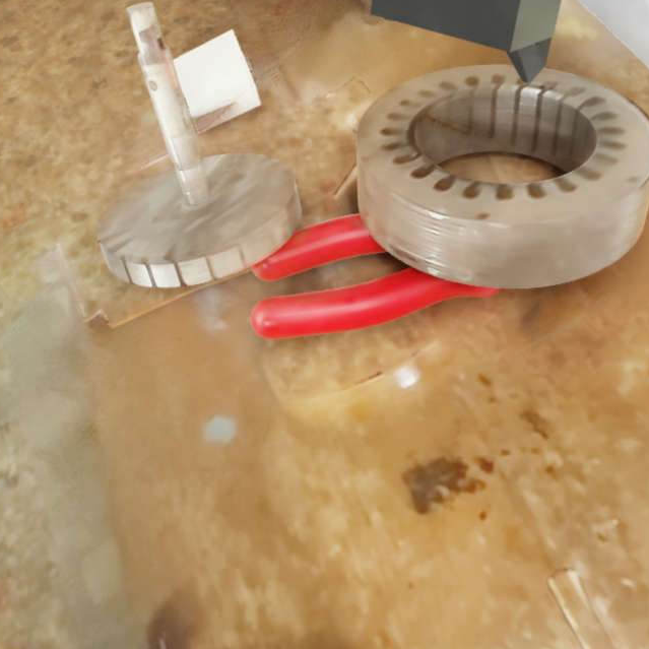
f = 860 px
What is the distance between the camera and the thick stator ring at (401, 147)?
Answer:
0.389 m
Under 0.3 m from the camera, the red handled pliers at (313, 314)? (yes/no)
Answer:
no
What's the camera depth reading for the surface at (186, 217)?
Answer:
0.415 m
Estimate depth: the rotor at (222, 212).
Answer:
0.411 m
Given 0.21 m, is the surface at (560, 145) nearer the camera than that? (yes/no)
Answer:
no
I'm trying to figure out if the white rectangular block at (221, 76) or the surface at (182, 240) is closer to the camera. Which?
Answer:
the surface at (182, 240)
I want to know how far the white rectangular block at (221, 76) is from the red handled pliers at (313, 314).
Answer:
0.203 m
